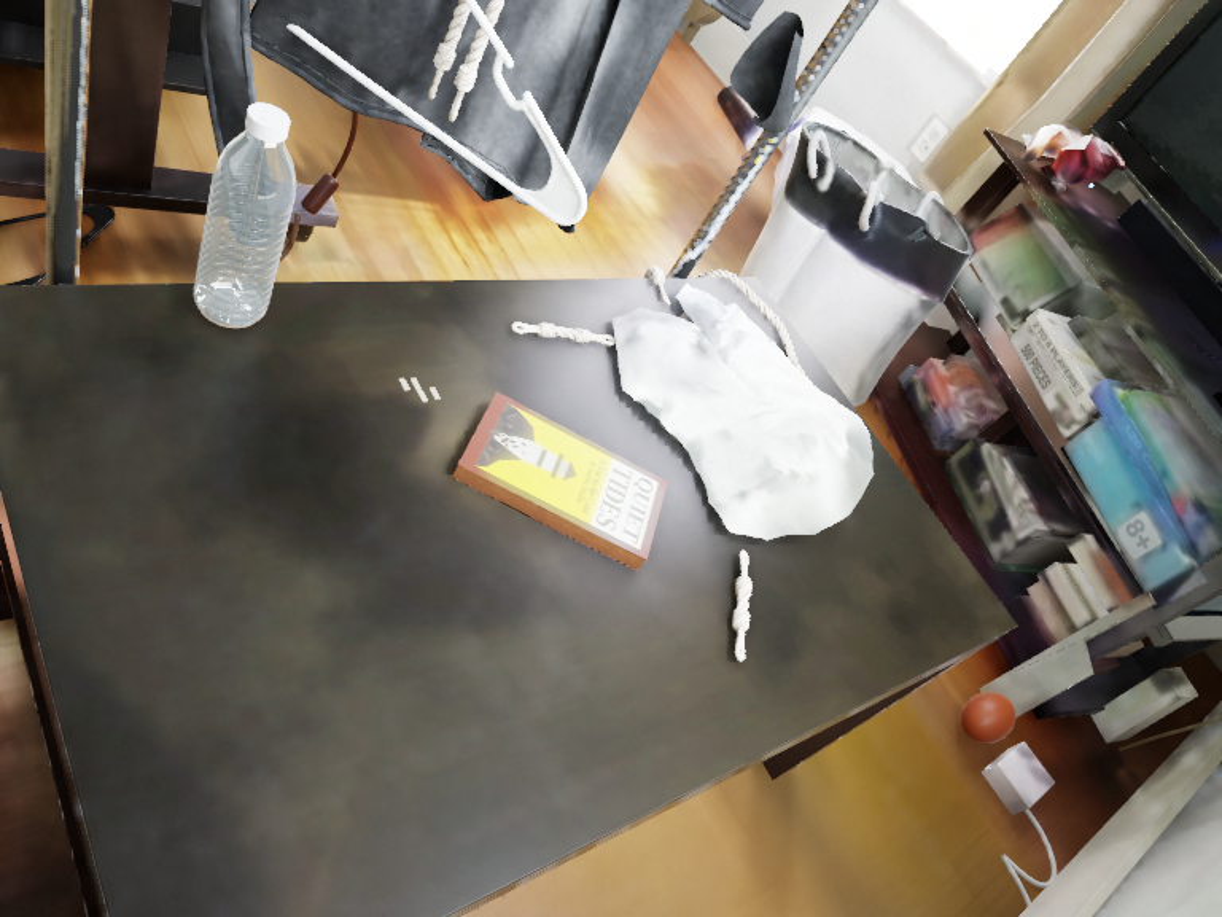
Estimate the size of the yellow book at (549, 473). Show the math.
Real size ≈ 18.8 cm
Edges: (474, 434), (655, 528)
Size in the image = sqrt((655 - 474)^2 + (528 - 434)^2) = 204 px
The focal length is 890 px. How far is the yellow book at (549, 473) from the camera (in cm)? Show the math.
Depth = focal length * real size / size in the image = 890 * 18.8 / 204 = 82.0 cm
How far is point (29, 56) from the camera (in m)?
1.321
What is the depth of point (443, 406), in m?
0.828
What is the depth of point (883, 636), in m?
0.910
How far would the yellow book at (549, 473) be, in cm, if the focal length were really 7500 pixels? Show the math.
Depth = focal length * real size / size in the image = 7500 * 18.8 / 204 = 691.2 cm
